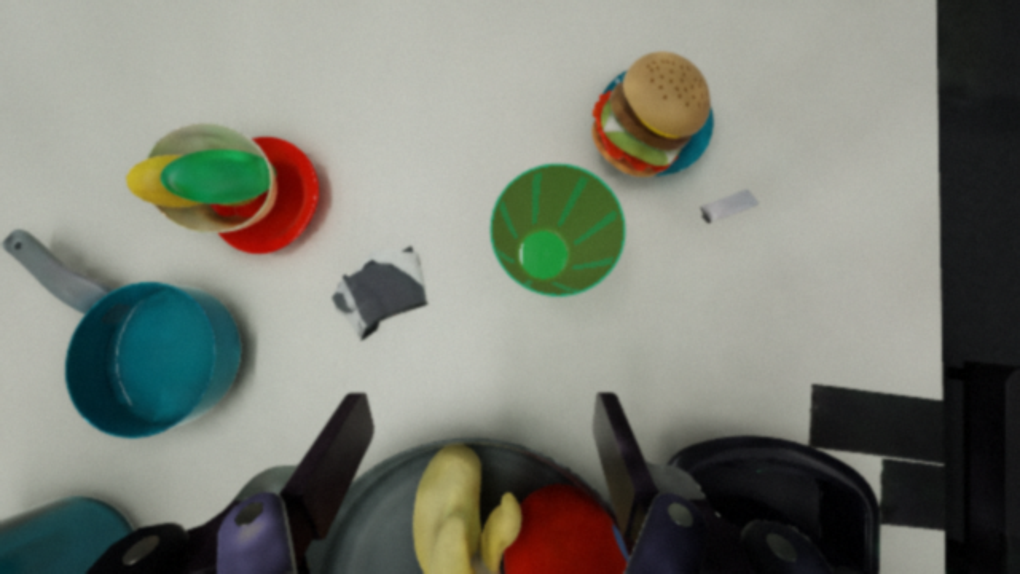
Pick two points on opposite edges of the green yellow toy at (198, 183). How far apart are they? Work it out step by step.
Actual span ~ 3.7 cm
Edge pixels: (197, 151), (199, 203)
Span in pixels = sqrt((199 - 197)**2 + (203 - 151)**2) = 52 px
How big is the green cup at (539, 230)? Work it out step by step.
Actual span ~ 7.9 cm
Edge pixels: (489, 230), (626, 230)
Span in pixels = 626 - 489 = 137 px
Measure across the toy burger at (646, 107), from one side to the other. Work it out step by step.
Actual span ~ 6.1 cm
Edge pixels: (621, 82), (683, 144)
Span in pixels = sqrt((683 - 621)**2 + (144 - 82)**2) = 88 px
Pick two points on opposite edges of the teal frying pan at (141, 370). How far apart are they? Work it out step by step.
Actual span ~ 9.9 cm
Edge pixels: (82, 417), (126, 285)
Span in pixels = sqrt((126 - 82)**2 + (417 - 285)**2) = 139 px
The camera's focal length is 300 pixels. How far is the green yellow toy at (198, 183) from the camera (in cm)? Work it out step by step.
Depth = focal length * actual span / span in pixels = 300 * 3.7 / 52 = 21.3 cm
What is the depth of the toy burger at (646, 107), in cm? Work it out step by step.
Depth = focal length * actual span / span in pixels = 300 * 6.1 / 88 = 20.8 cm
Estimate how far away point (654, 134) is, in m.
0.209
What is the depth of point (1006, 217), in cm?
105.4
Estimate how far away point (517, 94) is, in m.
0.270
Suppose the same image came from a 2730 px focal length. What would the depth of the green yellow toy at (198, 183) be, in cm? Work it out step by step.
Depth = focal length * actual span / span in pixels = 2730 * 3.7 / 52 = 194.2 cm
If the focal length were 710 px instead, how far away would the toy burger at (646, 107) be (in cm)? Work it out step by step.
Depth = focal length * actual span / span in pixels = 710 * 6.1 / 88 = 49.2 cm
